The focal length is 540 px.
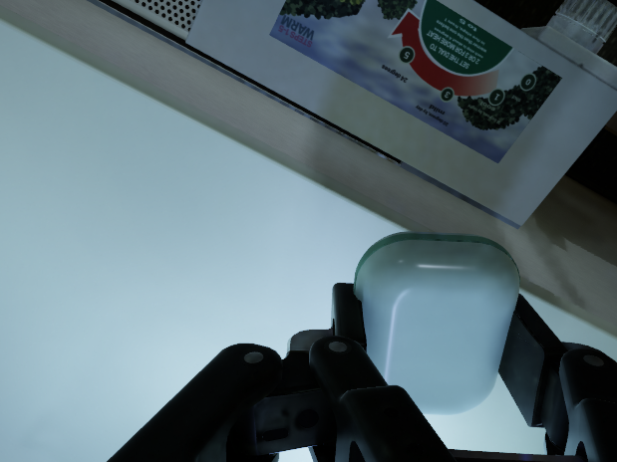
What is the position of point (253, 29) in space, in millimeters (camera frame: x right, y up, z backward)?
(-39, 143, -382)

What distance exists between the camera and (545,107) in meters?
0.401

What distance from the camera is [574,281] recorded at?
403 mm

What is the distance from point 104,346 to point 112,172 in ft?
0.350

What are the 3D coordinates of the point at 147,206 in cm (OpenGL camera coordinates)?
(-7.9, 1.2, -26.4)

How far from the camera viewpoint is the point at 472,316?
143mm

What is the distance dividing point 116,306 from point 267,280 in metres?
0.085

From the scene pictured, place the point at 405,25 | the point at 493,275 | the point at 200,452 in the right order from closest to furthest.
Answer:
1. the point at 200,452
2. the point at 493,275
3. the point at 405,25

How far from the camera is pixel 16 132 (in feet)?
0.816

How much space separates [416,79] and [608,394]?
32.2 cm

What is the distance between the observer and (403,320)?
0.144 metres

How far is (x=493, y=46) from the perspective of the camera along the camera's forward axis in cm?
38.2

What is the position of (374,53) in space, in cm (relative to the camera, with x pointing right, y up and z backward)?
(4.7, 12.8, -38.6)

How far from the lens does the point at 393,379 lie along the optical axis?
0.507ft

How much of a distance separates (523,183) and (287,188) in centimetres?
25.0

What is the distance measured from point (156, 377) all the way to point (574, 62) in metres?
0.357

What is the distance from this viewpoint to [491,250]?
142 millimetres

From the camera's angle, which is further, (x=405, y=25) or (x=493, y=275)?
(x=405, y=25)

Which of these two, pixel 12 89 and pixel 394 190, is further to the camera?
pixel 394 190

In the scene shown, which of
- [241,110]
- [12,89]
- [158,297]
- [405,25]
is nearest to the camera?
[12,89]

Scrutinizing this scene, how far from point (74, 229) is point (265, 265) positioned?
98 millimetres

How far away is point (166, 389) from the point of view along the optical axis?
12.49 inches

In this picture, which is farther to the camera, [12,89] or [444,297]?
[12,89]
